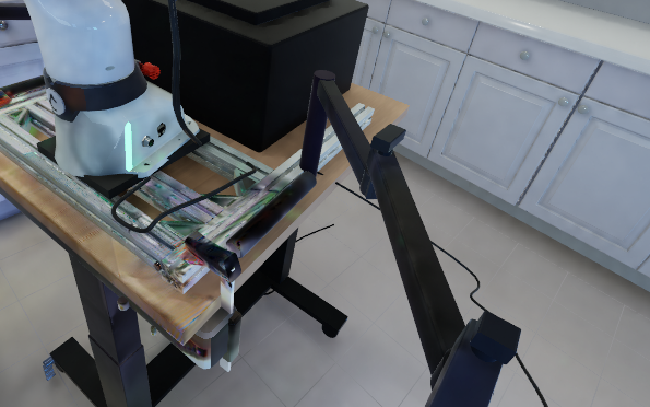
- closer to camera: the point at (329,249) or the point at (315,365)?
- the point at (315,365)
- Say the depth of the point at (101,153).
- approximately 0.537 m
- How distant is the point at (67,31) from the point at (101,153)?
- approximately 0.170 m
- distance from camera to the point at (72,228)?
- approximately 0.546 m
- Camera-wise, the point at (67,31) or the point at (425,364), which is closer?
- the point at (67,31)
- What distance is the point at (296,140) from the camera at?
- approximately 0.811 m
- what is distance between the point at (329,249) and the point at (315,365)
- approximately 0.517 m
